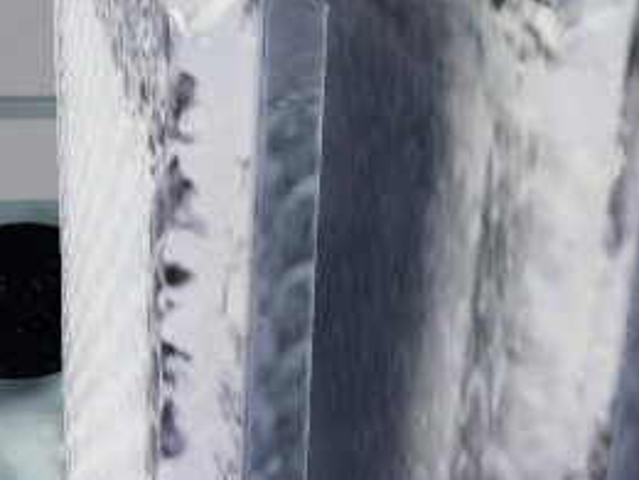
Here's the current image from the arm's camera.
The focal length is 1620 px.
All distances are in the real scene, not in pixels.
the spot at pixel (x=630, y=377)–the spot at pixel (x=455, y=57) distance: 5.0 cm.
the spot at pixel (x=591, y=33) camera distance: 17.1 cm.
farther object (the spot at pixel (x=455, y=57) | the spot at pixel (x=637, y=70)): The spot at pixel (x=455, y=57).
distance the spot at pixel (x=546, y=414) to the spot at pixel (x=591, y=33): 4.2 cm.
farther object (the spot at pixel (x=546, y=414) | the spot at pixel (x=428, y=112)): The spot at pixel (x=428, y=112).
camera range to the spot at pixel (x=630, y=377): 18.0 cm.
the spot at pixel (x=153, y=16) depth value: 20.6 cm.
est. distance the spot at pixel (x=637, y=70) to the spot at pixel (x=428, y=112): 5.5 cm.
